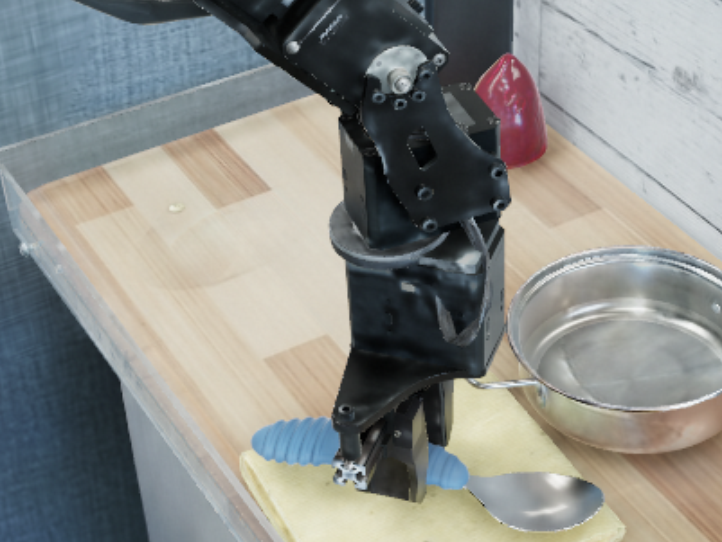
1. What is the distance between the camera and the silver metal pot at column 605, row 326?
about 0.674 metres
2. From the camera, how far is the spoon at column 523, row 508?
about 0.573 metres
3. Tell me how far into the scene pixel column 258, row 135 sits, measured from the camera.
about 0.804 metres
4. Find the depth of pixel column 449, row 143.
about 0.484 metres
